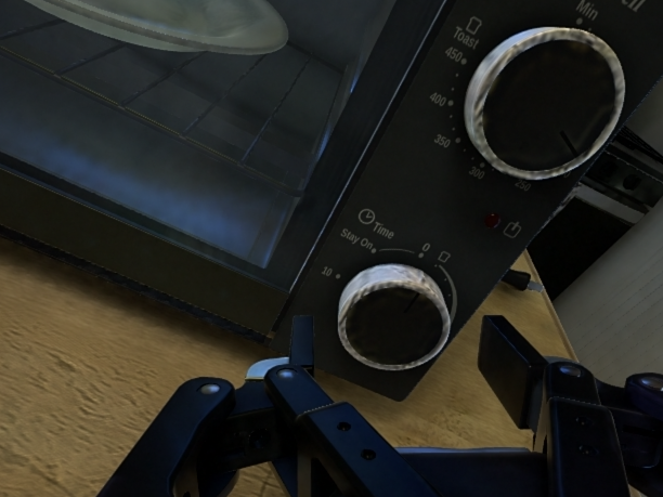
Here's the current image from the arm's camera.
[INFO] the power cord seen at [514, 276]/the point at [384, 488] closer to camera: point at [384, 488]
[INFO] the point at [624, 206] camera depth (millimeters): 1509
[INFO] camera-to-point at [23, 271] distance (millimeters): 203
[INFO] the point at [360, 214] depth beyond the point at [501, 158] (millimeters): 29
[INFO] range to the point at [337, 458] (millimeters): 82
